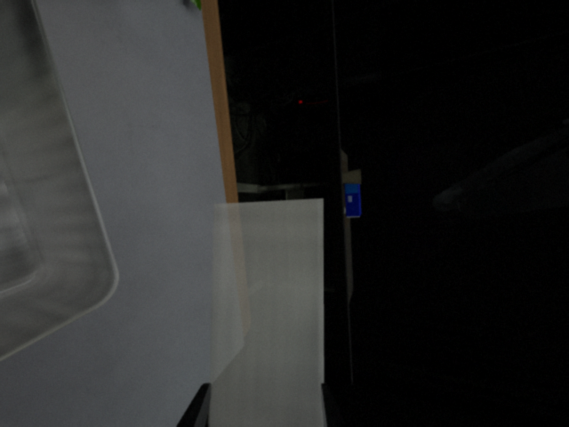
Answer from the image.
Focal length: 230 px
- In the actual world, the blue rectangular box seen at (351, 200) is how far from point (489, 203)? Reply in plain English.
- The vector from the blue rectangular box seen at (351, 200) to point (489, 203) has a length of 1.31 m.
- Please tell me the depth of the blue rectangular box seen at (351, 200) as seen from the camera. Reply in plain English.
- Along the camera's viewing axis, the blue rectangular box seen at (351, 200) is 1.35 m out.
- How far apart are point (157, 105) and point (75, 371) in real space, point to point? Reply in plain English.
- Point (157, 105) and point (75, 371) sit about 0.31 m from each other.
- Is it the case that point (348, 138) is closer to the camera than point (75, 371)?
- No.
- Guess how far point (376, 118) is from the lens. Reply in plain English.
- Point (376, 118) sits 1.75 m from the camera.
- Depth to point (371, 378), please. Reply in plain English.
- The photo places point (371, 378) at a depth of 1.14 m.
- Of point (489, 203) and point (382, 153), which has the smaller depth? Reply in plain English.
- In this photo, of point (489, 203) and point (382, 153), the one closer to the camera is point (489, 203).
